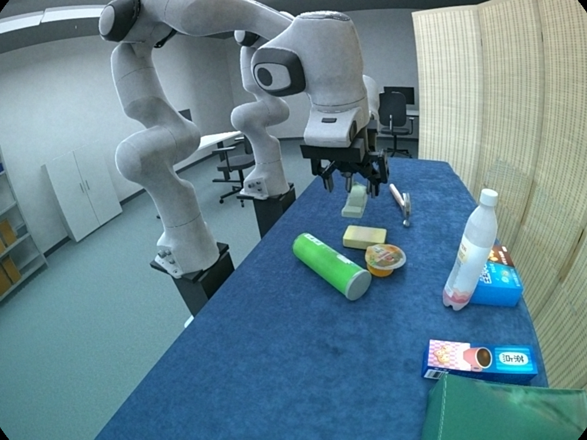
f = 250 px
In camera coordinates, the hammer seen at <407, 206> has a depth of 69.2 cm.
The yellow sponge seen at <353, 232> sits 67.1 cm from the camera.
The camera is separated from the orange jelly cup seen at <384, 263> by 52.9 cm.
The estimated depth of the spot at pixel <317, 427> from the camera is 27.4 cm.
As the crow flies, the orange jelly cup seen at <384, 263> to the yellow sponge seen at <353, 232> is 16.1 cm.
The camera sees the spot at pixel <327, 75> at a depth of 28.2 cm.
